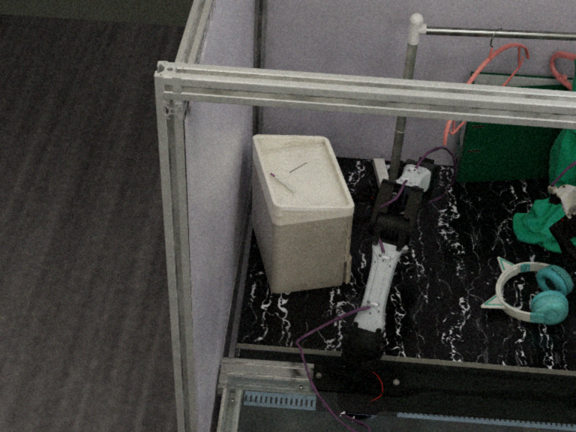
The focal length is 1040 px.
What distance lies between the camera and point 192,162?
1619 millimetres

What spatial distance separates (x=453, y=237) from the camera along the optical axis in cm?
270.5

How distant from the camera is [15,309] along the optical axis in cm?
348.2

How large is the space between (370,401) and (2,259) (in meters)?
1.811

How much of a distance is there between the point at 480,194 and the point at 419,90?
4.537ft

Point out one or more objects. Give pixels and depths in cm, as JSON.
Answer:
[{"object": "clothes rack", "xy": [412, 44], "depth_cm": 241.8}, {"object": "empty pink hanger", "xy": [519, 46], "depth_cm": 256.4}]

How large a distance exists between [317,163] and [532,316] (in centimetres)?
62.8

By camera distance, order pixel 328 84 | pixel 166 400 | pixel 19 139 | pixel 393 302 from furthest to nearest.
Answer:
pixel 19 139 → pixel 166 400 → pixel 393 302 → pixel 328 84

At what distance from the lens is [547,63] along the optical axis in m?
2.681

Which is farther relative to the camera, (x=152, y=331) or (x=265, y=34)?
(x=152, y=331)

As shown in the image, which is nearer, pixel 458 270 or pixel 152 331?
pixel 458 270

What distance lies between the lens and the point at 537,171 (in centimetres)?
286.8

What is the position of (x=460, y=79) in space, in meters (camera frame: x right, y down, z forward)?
(0.454, -0.358, 2.732)

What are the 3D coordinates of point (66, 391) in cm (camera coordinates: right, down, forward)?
(-69.0, 54.8, 323.9)

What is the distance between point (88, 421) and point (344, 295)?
3.478 ft

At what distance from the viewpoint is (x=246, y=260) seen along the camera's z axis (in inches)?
105.15

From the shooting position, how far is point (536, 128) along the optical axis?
2.763m

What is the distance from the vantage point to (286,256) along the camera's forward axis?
245.5 centimetres
